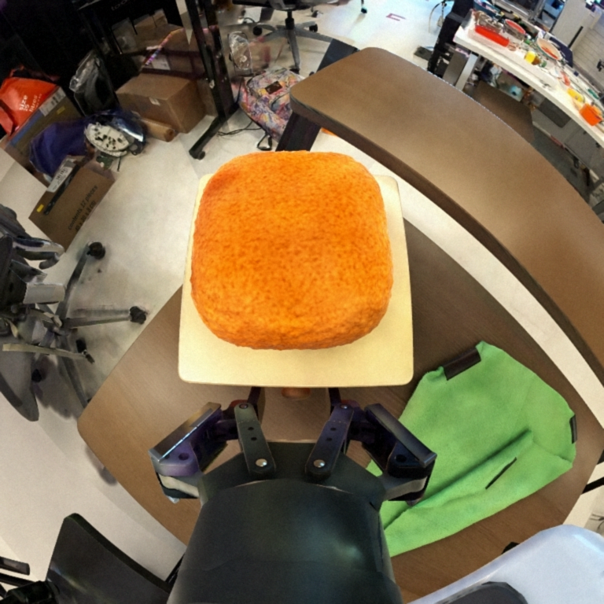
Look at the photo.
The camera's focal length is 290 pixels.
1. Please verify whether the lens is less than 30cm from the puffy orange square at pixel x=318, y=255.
yes
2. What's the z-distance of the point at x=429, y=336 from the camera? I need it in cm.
approximately 28.6cm
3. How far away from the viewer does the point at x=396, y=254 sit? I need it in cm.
approximately 18.7cm
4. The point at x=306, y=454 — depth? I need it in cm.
approximately 13.0cm
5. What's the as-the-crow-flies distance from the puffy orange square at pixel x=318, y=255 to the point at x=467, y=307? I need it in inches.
approximately 9.9in
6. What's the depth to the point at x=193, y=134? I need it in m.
approximately 1.217m
